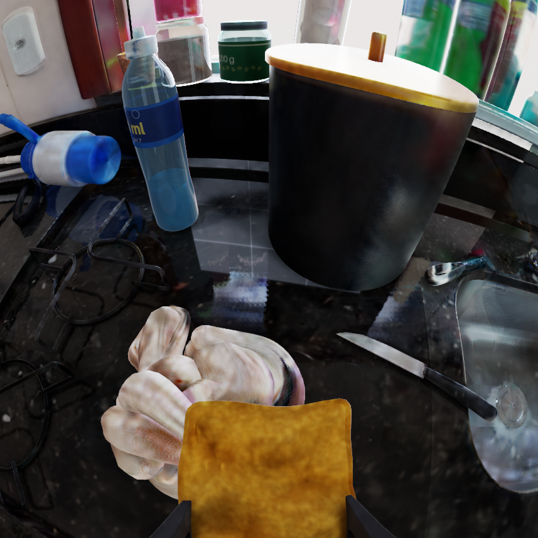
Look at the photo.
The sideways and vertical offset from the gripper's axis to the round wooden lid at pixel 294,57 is 2.2 cm right and 24.0 cm up.
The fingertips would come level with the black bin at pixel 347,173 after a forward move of 14.1 cm.
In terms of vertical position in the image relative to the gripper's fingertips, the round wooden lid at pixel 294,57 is further up.
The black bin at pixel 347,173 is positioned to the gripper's right.
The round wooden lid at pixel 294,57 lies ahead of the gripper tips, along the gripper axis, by 13.1 cm.
